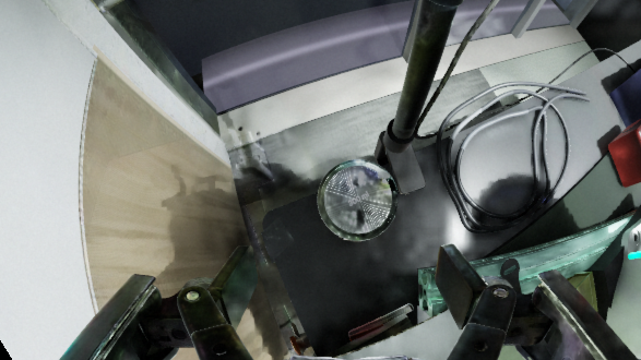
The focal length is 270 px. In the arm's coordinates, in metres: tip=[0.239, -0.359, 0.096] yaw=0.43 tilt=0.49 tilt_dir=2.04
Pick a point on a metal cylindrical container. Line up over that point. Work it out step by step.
Metal cylindrical container: pixel (357, 198)
Spot straight below the gripper: (345, 246)
Gap right in the picture: about 0.009 m
Gap up in the picture: about 0.037 m
Picture right, in the arm's axes = (cos(yaw), sin(yaw)) = (cos(0.43), sin(0.43)) = (0.909, 0.417)
Picture up, in the arm's axes = (-sin(yaw), cos(yaw)) = (-0.417, 0.909)
Move = gap right * picture right + gap up * picture up = 0.009 * (0.909, 0.417) + 0.037 * (-0.417, 0.909) = (-0.007, 0.037) m
Target = tip + move = (0.239, -0.359) + (-0.007, 0.037) = (0.232, -0.322) m
Distance to move = sqrt((-0.007)^2 + 0.037^2) = 0.038 m
Lined up before moving (within 0.02 m)? 0.038 >= 0.02, so no
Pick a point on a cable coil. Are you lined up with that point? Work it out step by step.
Cable coil: pixel (459, 196)
Spot straight below the gripper: (345, 246)
Gap right in the picture: about 0.113 m
Gap up in the picture: about 0.042 m
Picture right, in the arm's axes = (cos(yaw), sin(yaw)) = (cos(0.43), sin(0.43)) = (0.909, 0.417)
Picture up, in the arm's axes = (-sin(yaw), cos(yaw)) = (-0.417, 0.909)
Move = gap right * picture right + gap up * picture up = 0.113 * (0.909, 0.417) + 0.042 * (-0.417, 0.909) = (0.085, 0.085) m
Target = tip + move = (0.239, -0.359) + (0.085, 0.085) = (0.324, -0.274) m
Distance to move = sqrt(0.085^2 + 0.085^2) = 0.120 m
Lined up (within 0.02 m)? 0.120 >= 0.02, so no
